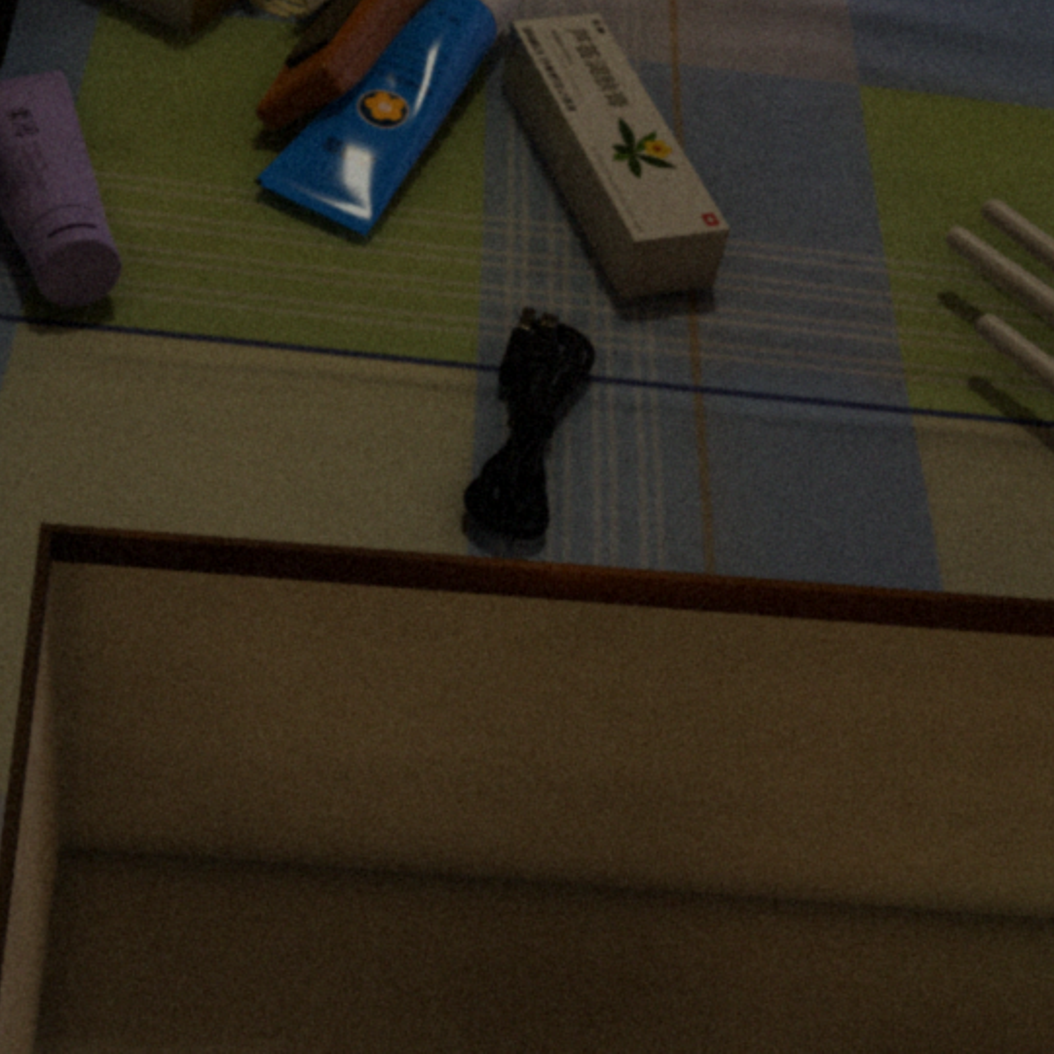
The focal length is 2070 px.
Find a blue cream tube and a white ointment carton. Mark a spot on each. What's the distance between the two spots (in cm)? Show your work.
Blue cream tube: at (382, 125), depth ~ 74.8 cm
White ointment carton: at (636, 172), depth ~ 72.5 cm
Gap across the image ~ 9.1 cm
Depth gap = 74.8 - 72.5 = 2.3 cm
Distance = sqrt(gap across the image**2 + depth gap**2) = sqrt(9.1**2 + 2.3**2) = 9.4 cm
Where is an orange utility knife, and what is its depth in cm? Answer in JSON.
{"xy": [367, 36], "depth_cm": 76.1}
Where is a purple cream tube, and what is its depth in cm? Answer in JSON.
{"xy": [51, 232], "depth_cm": 66.4}
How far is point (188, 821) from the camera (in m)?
0.53
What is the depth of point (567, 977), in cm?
52.7
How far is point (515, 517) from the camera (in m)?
0.63
